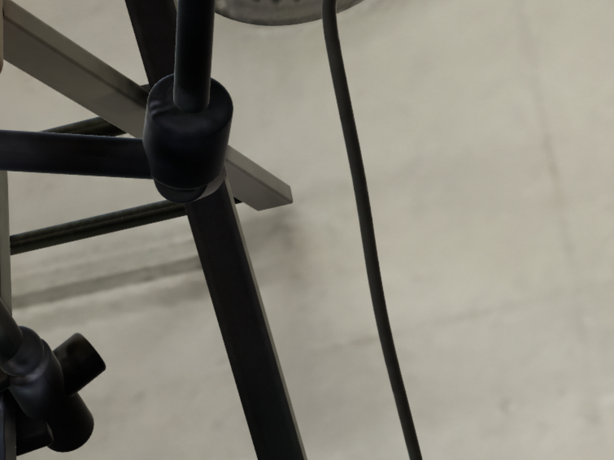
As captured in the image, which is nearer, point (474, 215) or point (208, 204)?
point (208, 204)

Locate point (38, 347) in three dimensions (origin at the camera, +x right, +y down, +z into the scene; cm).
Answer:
(-11.9, 5.2, 129.7)

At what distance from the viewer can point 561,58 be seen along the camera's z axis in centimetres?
232.7

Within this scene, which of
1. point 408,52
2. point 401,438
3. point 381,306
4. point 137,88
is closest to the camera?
point 381,306

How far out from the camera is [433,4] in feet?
7.855

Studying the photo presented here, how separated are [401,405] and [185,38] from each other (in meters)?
0.170

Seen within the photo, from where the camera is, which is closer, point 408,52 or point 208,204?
point 208,204

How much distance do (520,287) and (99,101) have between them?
1.687ft

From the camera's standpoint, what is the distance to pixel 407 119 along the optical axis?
2.332 meters

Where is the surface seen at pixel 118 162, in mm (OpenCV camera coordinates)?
(-79, -28, 1213)

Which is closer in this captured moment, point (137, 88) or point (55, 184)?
point (137, 88)

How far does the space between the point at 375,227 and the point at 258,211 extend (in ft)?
0.332

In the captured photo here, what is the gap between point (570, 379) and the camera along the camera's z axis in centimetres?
215.3

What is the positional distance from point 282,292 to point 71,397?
94.4 cm

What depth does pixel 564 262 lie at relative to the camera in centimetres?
221.4

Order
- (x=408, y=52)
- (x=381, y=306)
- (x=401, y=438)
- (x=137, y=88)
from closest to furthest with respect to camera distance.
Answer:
1. (x=381, y=306)
2. (x=137, y=88)
3. (x=401, y=438)
4. (x=408, y=52)

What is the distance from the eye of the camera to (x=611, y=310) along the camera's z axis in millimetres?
2179

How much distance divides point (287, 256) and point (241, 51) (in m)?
0.219

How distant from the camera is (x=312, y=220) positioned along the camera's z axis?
90.51 inches

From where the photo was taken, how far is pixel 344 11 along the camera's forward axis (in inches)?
95.07

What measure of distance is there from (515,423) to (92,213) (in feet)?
1.385

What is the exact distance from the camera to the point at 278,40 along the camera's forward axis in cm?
241.5

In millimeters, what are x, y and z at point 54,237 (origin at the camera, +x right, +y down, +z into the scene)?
(-197, 6, 2273)
